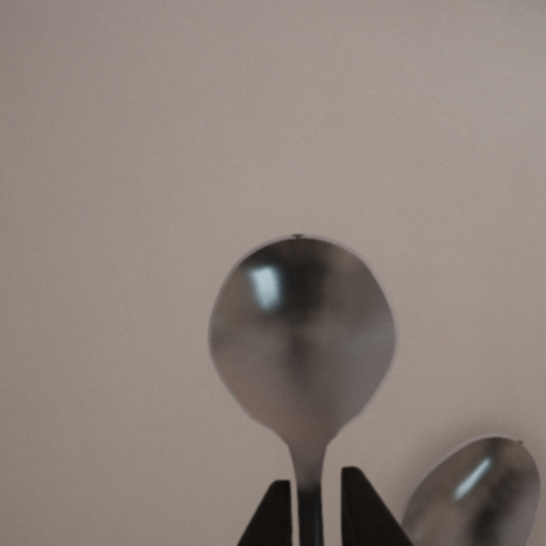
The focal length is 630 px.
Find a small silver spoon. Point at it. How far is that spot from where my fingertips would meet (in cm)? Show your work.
Where the fingertips would meet: at (316, 500), depth ≈ 11.3 cm
Small silver spoon: at (279, 309), depth ≈ 11.1 cm
Forward = object depth − fingertip depth = 11.1 − 11.3 = -0.2 cm
Right of the fingertips ≈ -0.7 cm
Down from the fingertips ≈ -3.4 cm
Straight-line distance = √(forward² + right² + down²) = √((-0.2)² + (-0.7)² + (-3.4)²) = 3.5 cm
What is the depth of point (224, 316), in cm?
10.8
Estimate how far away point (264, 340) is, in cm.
11.1
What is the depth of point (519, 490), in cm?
19.7
